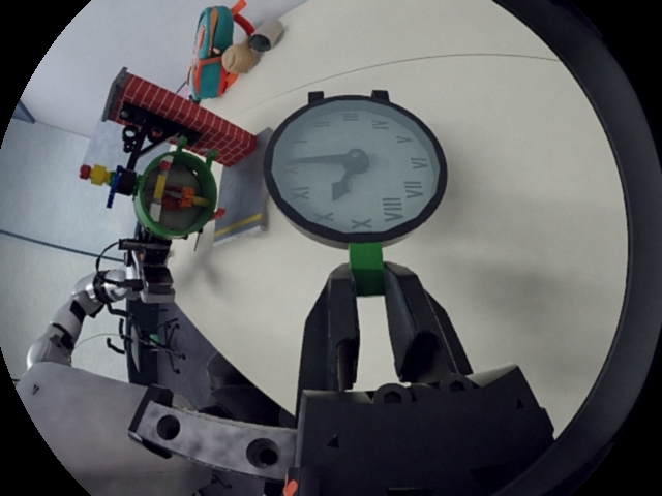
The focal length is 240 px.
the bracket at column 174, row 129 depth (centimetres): 22.1
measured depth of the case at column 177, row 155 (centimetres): 21.3
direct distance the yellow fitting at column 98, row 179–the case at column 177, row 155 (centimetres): 9.4
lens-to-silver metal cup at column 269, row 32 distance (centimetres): 36.0
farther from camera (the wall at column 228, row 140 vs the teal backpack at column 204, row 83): teal backpack
